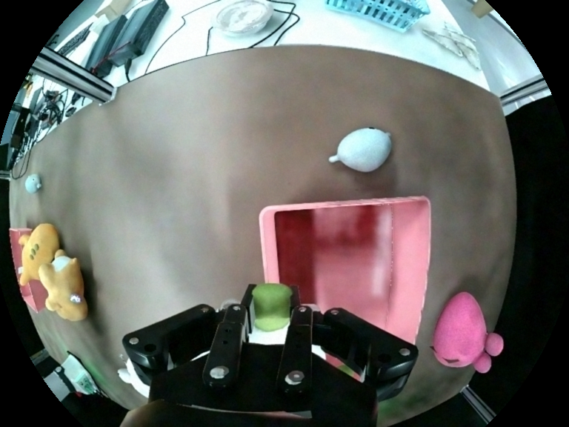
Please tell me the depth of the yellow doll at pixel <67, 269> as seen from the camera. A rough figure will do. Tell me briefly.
11 inches or so.
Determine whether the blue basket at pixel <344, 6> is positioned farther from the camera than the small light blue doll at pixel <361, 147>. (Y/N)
Y
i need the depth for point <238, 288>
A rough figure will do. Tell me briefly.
Maybe 14 inches.
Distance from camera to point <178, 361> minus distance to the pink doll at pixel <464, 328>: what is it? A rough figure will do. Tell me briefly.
My estimate is -7 inches.
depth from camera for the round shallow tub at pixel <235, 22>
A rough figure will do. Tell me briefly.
Looks like 11 inches.
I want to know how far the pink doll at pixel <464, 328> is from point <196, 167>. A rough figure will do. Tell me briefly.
roughly 25 inches
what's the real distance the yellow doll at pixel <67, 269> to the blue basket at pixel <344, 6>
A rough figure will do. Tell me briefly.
~39 inches
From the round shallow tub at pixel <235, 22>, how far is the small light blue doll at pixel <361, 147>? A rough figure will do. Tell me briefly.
They're about 15 inches apart.
